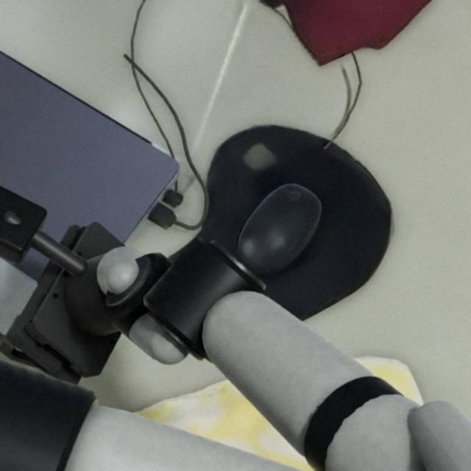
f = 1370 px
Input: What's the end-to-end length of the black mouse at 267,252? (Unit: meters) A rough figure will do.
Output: around 0.1 m
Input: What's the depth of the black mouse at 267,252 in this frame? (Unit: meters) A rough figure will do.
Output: around 1.2 m
